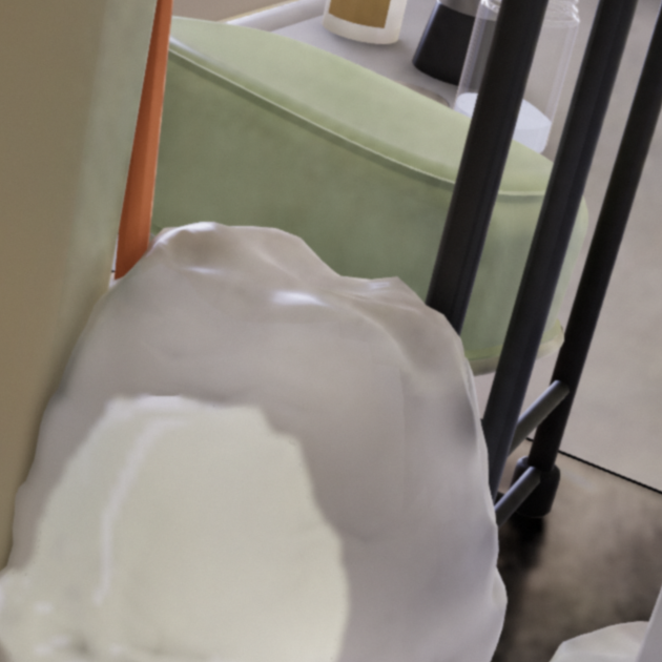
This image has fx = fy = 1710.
In the real scene, the spot at (539,240) and the black metal rack at (552,411) are separated by 13.3 centimeters, point to point.
In the real scene, the short white cylinder at (371,3) and the translucent bag at (369,528) are separated by 75.0 centimeters, point to point.
In the real scene, the spot at (166,614) and the spot at (140,85) are separated by 9.9 centimeters, point to point.
In the real scene, the spot at (543,211) and the spot at (18,19) are separated by 14.9 centimeters, point to point.
In the real scene, the spot at (601,338) and the spot at (393,275) are separated by 29.7 centimeters, point to point.
Measured from the camera, the black metal rack at (552,411) is 53.0 centimeters away.
For the translucent bag at (369,528) versus the short white cylinder at (371,3), the deeper object is the short white cylinder.
Weighing the spot at (166,614) against the spot at (543,211) for camera distance, the nearer is the spot at (166,614).
